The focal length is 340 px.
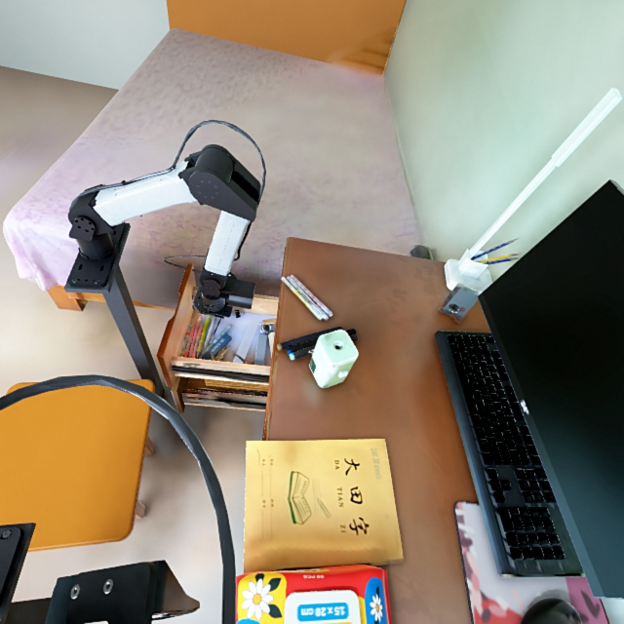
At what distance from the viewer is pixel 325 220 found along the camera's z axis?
1.431 metres

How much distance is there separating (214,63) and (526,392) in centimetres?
246.8

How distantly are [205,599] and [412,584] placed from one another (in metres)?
0.834

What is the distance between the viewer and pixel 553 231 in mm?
640

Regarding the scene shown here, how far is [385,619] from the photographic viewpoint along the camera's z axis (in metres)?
0.453

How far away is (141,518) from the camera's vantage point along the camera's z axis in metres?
1.115

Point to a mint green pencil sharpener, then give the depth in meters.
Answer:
[329,356], 0.610 meters

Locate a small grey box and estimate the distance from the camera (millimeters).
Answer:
(462,300), 836 millimeters

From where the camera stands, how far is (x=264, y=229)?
1343mm

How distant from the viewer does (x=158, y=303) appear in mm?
1371

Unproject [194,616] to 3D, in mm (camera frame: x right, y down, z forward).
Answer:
(-343, 891, 1007)

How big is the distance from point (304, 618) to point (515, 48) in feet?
4.796

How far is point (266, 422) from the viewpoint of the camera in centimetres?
62.5

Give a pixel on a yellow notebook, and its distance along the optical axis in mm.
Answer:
(348,505), 562 mm

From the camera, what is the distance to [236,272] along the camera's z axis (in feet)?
4.107

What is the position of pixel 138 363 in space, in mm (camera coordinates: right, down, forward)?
(-559, 165, 1114)

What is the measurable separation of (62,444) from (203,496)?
0.533 m

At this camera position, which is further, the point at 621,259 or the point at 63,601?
the point at 621,259

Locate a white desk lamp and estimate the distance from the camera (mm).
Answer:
[478,282], 923 mm

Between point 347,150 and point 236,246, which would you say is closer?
point 236,246

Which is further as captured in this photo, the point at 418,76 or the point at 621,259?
the point at 418,76
